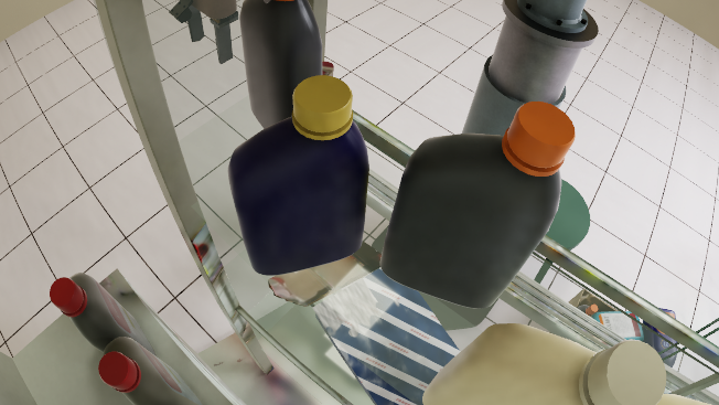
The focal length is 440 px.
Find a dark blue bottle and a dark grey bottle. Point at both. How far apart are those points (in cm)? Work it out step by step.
Dark blue bottle: at (301, 205), depth ≈ 34.7 cm
Dark grey bottle: at (471, 243), depth ≈ 34.3 cm
Difference in the image plane ≈ 14.0 cm
Depth difference = 34.7 - 34.3 = 0.4 cm
Total distance = √(difference in the image plane² + depth difference²) = √(14.0² + 0.4²) = 14.0 cm
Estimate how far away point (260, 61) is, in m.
0.45
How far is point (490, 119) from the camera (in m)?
0.86
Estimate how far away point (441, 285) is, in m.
0.41
